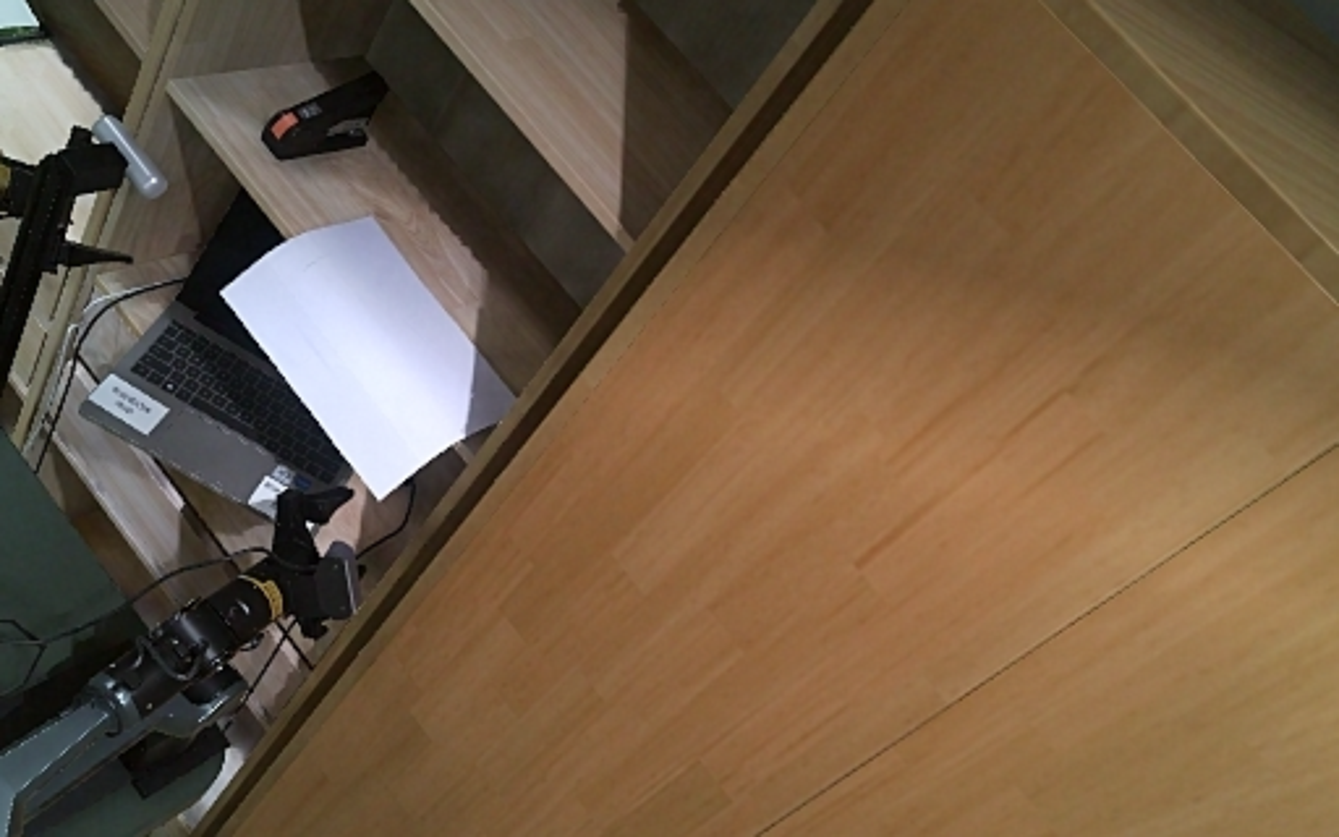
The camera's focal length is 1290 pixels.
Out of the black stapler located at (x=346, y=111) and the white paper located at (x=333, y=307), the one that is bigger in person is the white paper.
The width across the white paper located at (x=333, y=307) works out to 0.2 metres.
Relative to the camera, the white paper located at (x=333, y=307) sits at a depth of 1.4 metres.
